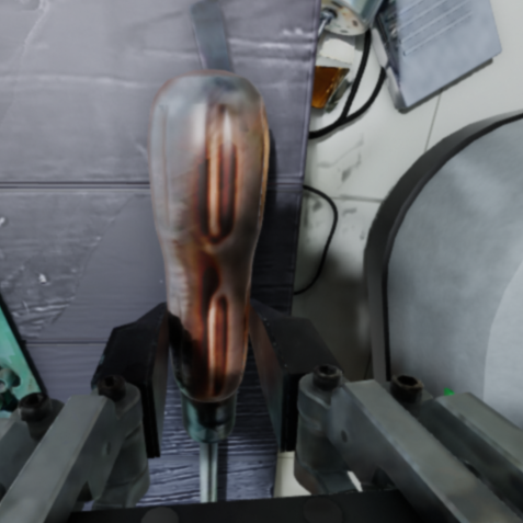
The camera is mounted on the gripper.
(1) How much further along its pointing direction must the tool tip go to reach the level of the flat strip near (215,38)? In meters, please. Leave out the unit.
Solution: 0.013
